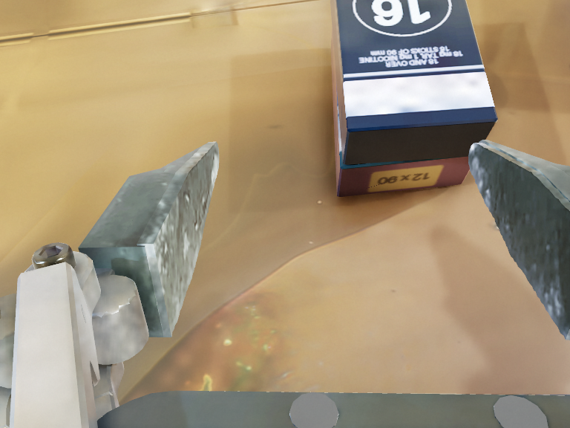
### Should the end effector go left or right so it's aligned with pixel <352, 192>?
Right

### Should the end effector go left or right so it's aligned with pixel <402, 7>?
Right

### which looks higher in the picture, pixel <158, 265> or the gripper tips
The gripper tips

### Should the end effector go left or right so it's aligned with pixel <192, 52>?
Left

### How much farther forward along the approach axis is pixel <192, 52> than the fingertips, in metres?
0.145 m

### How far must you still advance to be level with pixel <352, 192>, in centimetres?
6.3 cm

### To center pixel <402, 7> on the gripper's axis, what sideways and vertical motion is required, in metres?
0.030 m to the right, 0.026 m up

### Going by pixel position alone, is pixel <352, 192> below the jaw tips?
Yes

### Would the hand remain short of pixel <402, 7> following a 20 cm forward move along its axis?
No

